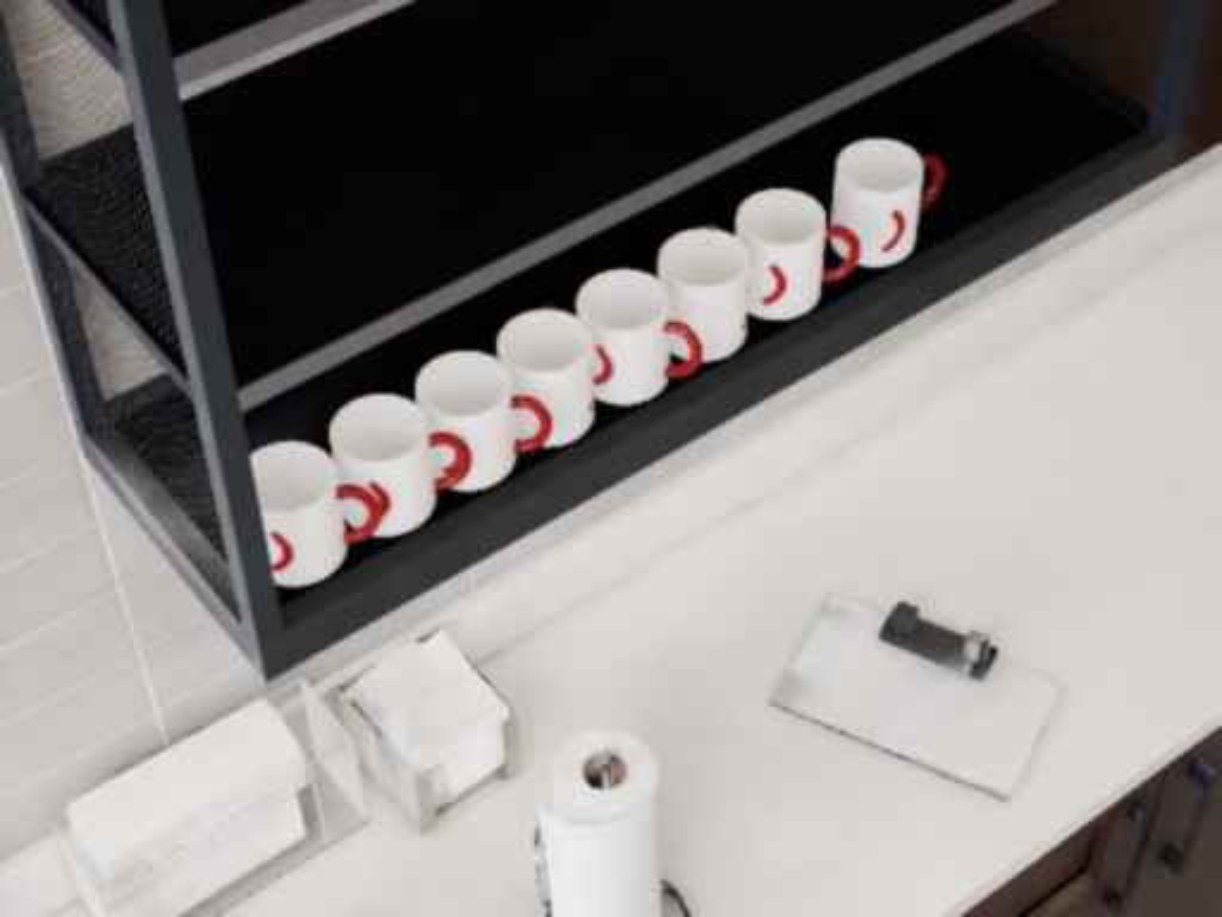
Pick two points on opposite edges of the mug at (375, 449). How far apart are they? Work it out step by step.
Physical size ≈ 11.4 cm
Opposite edges: (336, 414), (434, 502)
Size in pixels = √((434 - 336)² + (502 - 414)²) = 132 px
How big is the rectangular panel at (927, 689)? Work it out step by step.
Physical size ≈ 29.7 cm
Opposite edges: (804, 638), (1037, 735)
Size in pixels = √((1037 - 804)² + (735 - 638)²) = 252 px
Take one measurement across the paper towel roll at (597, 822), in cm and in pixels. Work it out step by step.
Physical size ≈ 12.0 cm
Opposite edges: (542, 822), (661, 822)
Size in pixels = 661 - 542 = 119 px
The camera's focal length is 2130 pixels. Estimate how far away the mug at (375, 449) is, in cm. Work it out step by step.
Distance from the camera = focal length · physical size / size in pixels = 2130 · 11.4 / 132 = 184.0 cm
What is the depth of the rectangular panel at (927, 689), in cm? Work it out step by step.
Distance from the camera = focal length · physical size / size in pixels = 2130 · 29.7 / 252 = 251.0 cm
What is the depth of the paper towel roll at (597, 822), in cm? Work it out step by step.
Distance from the camera = focal length · physical size / size in pixels = 2130 · 12.0 / 119 = 214.8 cm
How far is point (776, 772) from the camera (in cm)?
243.7
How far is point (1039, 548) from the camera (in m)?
2.660
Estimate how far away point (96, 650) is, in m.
2.141
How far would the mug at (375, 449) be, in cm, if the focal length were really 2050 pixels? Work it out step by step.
Distance from the camera = focal length · physical size / size in pixels = 2050 · 11.4 / 132 = 177.0 cm
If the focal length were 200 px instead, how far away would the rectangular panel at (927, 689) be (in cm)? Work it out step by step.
Distance from the camera = focal length · physical size / size in pixels = 200 · 29.7 / 252 = 23.6 cm
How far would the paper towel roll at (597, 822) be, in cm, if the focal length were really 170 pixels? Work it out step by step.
Distance from the camera = focal length · physical size / size in pixels = 170 · 12.0 / 119 = 17.1 cm
